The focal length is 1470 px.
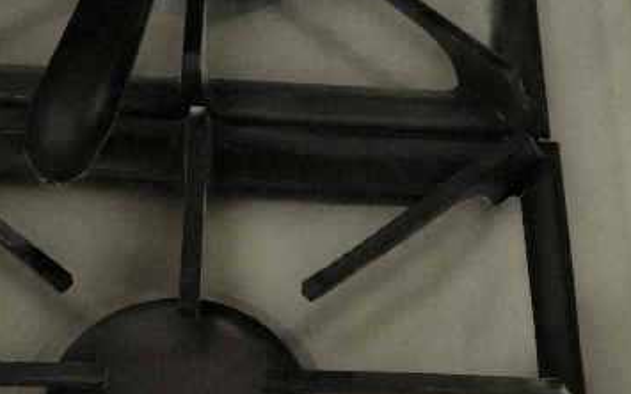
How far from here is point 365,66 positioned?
574 mm

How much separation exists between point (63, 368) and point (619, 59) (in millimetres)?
246

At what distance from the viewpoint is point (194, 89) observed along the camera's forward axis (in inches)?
20.69

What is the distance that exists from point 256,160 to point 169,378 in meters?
0.091

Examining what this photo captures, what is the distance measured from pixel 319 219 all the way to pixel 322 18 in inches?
3.77

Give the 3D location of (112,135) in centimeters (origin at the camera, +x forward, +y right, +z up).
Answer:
(52.1, -7.0, 2.1)

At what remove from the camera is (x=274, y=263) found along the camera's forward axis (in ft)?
1.707

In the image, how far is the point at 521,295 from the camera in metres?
0.502

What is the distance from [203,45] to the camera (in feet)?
1.744

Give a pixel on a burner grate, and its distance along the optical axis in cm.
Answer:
[518,91], 53.1 cm

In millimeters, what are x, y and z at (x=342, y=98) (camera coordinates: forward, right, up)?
(539, 10, 36)

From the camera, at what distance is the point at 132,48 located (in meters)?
0.464

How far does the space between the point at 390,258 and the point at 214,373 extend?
0.084 meters

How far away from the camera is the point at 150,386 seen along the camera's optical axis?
47.2 centimetres

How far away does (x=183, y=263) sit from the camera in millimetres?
473
